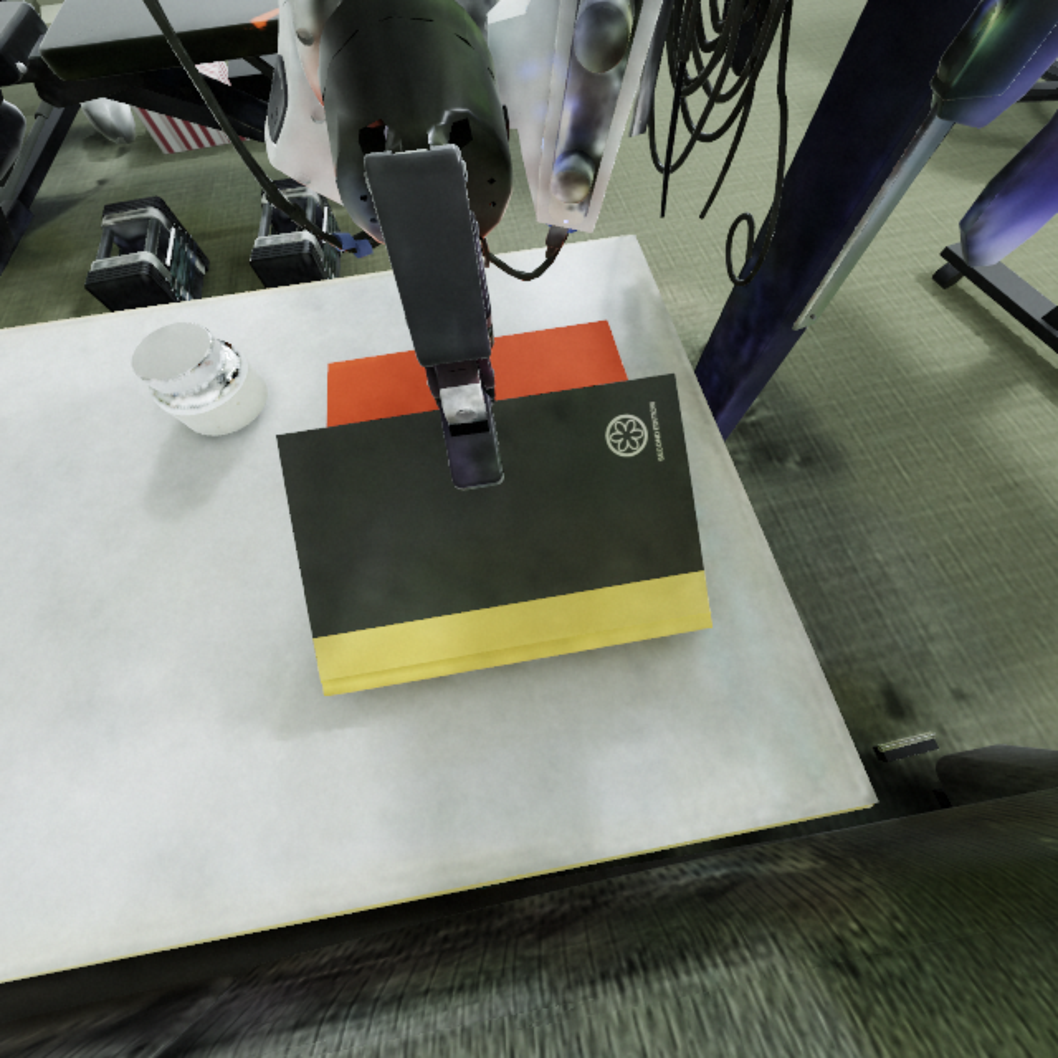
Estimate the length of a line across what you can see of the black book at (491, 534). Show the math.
True size ~ 24.0 cm
Edges: (299, 565), (694, 503)
Apparent size = sqrt((694 - 299)**2 + (565 - 503)**2) = 400 px
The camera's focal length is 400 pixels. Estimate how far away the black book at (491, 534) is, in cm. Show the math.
Depth = focal length * true size / apparent size = 400 * 24.0 / 400 = 24.0 cm
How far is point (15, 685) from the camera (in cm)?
28.9
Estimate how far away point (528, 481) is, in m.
0.241
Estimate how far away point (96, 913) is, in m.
0.237
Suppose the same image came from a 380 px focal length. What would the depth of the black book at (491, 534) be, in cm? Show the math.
Depth = focal length * true size / apparent size = 380 * 24.0 / 400 = 22.8 cm
